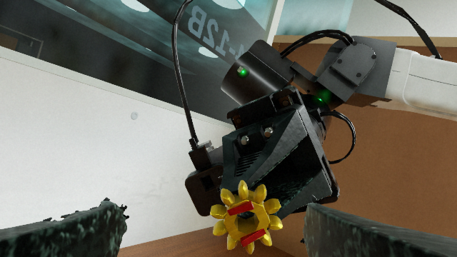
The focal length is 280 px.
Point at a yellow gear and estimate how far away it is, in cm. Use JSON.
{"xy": [243, 228], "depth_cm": 15.5}
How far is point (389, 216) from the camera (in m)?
0.850
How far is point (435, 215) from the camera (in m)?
0.789
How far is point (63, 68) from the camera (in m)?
0.562
